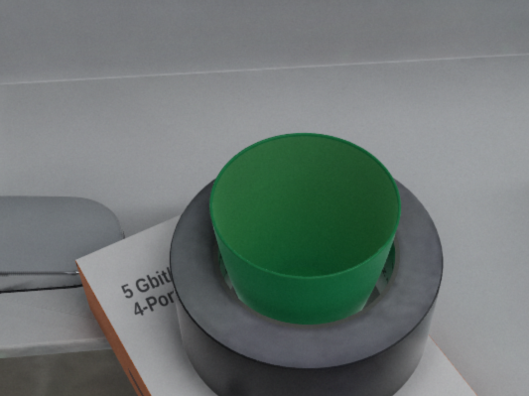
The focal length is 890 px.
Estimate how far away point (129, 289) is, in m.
0.425
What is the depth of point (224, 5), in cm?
54.6
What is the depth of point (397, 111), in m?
0.568
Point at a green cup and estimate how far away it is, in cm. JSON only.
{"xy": [285, 197], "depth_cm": 40.5}
